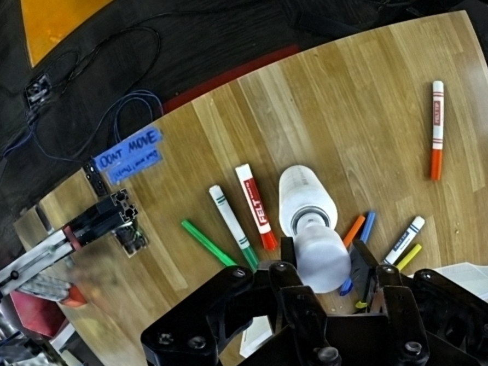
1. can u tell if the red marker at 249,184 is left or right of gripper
left
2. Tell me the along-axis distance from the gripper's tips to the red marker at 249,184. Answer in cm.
18.9cm
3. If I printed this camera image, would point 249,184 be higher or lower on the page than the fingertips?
higher
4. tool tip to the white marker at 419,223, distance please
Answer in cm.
26.4cm
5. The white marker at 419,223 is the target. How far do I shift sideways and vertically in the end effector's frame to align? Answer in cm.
17.6cm to the right, 5.1cm down
